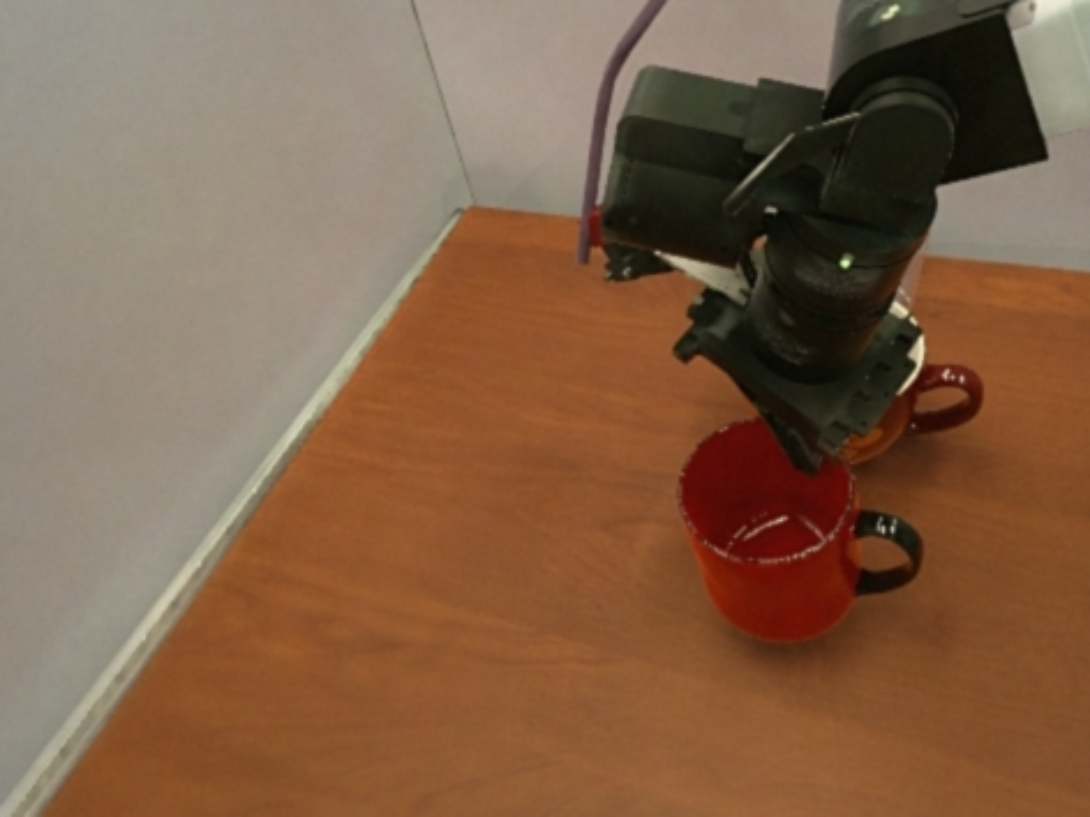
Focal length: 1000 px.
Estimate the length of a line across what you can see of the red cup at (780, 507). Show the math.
Physical size ≈ 11.2 cm
Edges: (732, 422), (843, 616)
Size in the image = √((843 − 732)² + (616 − 422)²) = 224 px
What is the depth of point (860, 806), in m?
0.491
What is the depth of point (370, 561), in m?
0.654
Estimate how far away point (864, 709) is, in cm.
52.5
